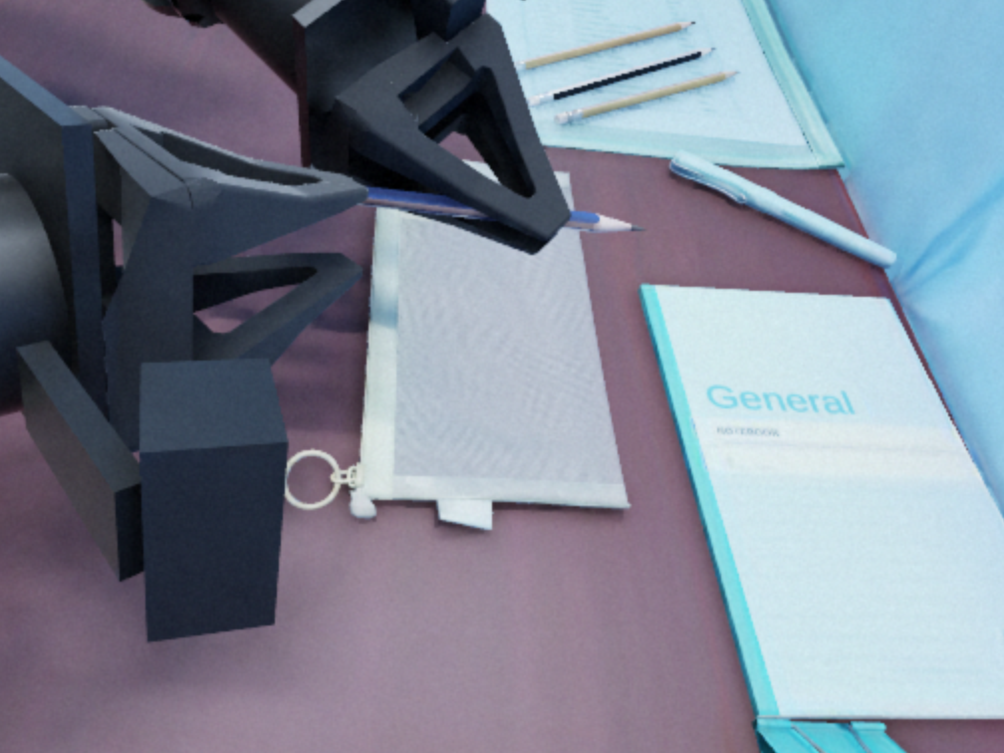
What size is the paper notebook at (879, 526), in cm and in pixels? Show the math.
Actual span ≈ 20.7 cm
Edges: (815, 294), (932, 718)
Apparent span = √((932 − 815)² + (718 − 294)²) = 440 px
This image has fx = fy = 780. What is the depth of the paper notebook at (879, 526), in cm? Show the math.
Distance from the camera = focal length × actual span / apparent span = 780 × 20.7 / 440 = 36.7 cm
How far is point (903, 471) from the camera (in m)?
0.361
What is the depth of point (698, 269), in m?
0.437
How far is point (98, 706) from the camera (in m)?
0.269
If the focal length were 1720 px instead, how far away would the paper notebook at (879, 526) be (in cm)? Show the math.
Distance from the camera = focal length × actual span / apparent span = 1720 × 20.7 / 440 = 80.9 cm
